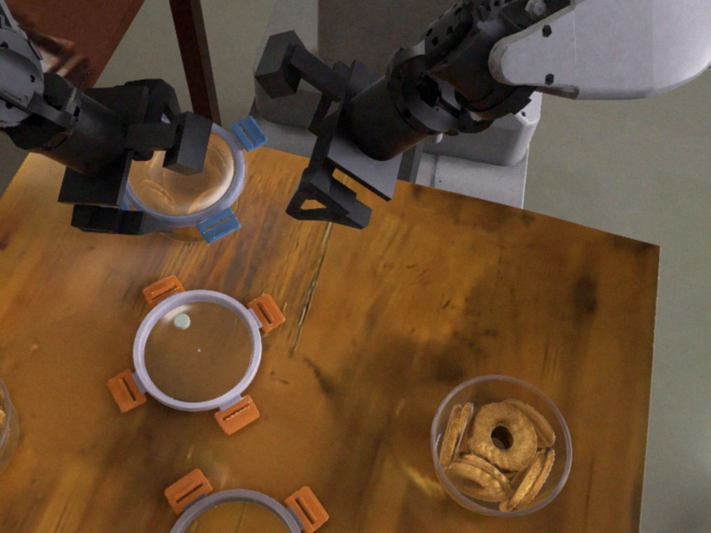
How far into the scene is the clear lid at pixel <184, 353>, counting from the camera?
Roughly 0.697m.
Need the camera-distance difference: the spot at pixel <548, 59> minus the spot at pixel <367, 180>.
Roughly -0.103m.
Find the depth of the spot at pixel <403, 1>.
Roughly 0.810m.
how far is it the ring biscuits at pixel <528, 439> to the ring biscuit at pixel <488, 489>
Roughly 0.055m.
